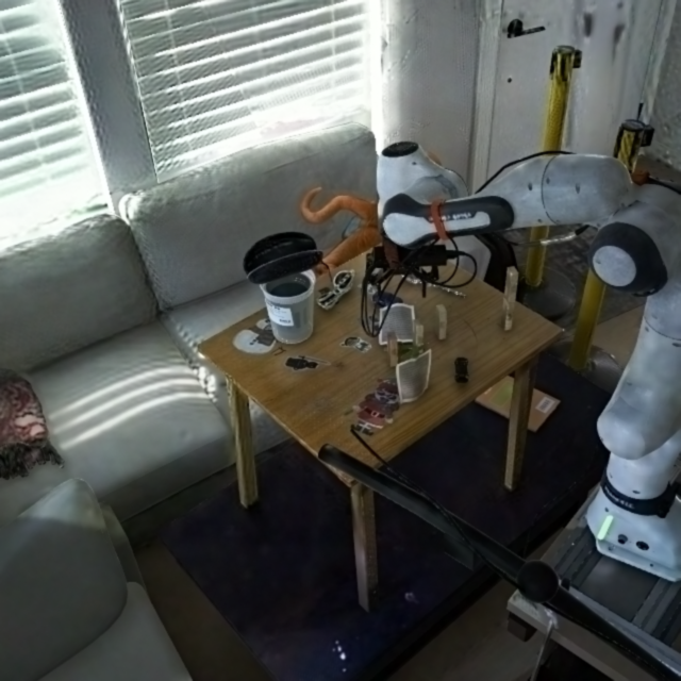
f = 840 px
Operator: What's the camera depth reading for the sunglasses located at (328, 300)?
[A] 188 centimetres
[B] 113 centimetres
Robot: [A]
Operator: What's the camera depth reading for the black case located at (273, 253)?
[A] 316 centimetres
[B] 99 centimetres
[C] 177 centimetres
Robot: [C]
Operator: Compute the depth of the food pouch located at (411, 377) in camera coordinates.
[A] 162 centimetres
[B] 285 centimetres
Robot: [A]
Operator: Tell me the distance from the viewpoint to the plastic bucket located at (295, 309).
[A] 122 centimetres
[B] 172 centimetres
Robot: [B]
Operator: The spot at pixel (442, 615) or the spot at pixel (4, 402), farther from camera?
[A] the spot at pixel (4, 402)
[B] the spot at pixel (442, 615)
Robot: [A]
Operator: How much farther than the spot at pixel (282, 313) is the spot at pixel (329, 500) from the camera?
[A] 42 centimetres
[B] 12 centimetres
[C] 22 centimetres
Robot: [A]
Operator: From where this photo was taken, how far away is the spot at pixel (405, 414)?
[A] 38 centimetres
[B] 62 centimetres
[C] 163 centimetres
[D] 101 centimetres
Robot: [C]
